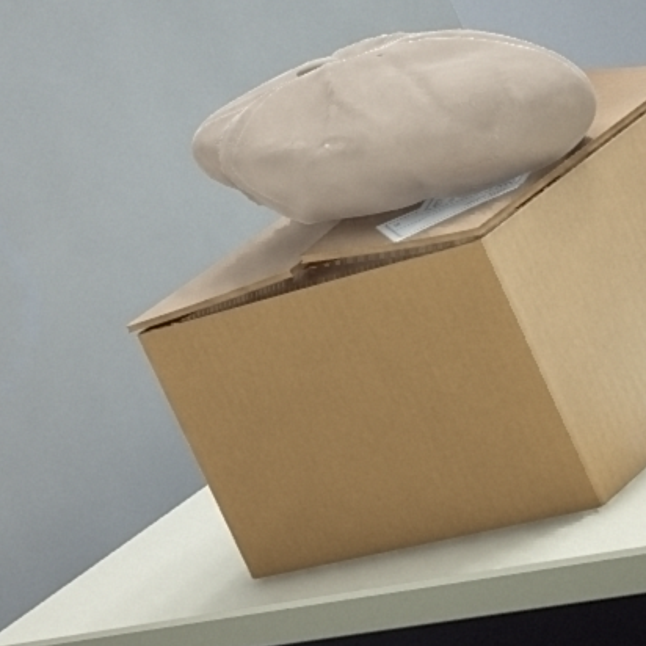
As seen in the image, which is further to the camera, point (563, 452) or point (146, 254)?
point (146, 254)

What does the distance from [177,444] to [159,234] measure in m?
0.135

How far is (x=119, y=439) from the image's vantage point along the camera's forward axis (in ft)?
7.299

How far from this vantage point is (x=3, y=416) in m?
2.165

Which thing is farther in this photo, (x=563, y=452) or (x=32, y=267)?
(x=32, y=267)

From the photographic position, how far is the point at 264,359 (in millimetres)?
1849

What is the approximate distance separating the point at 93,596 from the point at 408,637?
0.198 meters

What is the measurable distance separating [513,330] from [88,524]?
52.2 cm

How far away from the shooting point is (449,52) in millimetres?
1800

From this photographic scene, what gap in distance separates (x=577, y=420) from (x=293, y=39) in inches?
26.97

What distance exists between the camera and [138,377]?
7.362 ft

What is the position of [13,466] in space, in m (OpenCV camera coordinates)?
(-0.187, 0.087, 2.163)

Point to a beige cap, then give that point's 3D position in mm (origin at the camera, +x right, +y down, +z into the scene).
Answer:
[394,151], at (35, -85, 1765)

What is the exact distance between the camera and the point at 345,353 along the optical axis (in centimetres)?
181.5

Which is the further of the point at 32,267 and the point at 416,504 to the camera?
the point at 32,267

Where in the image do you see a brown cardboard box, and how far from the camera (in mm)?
[602, 301], 1795 mm

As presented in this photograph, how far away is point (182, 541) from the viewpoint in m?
2.075

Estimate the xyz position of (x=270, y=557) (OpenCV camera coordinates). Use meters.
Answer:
(-0.028, 0.125, 1.907)

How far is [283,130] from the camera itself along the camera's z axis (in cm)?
180.7
